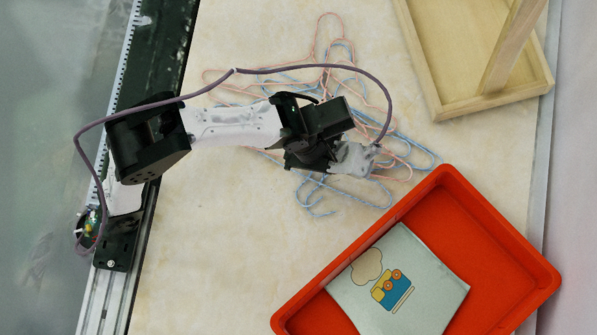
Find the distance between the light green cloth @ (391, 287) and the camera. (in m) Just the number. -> 1.41
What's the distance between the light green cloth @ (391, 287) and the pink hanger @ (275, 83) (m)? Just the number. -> 0.46
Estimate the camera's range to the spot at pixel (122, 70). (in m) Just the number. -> 1.56
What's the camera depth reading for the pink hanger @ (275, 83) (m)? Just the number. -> 1.52
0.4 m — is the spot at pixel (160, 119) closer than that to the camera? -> No
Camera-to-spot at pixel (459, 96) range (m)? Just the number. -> 1.52
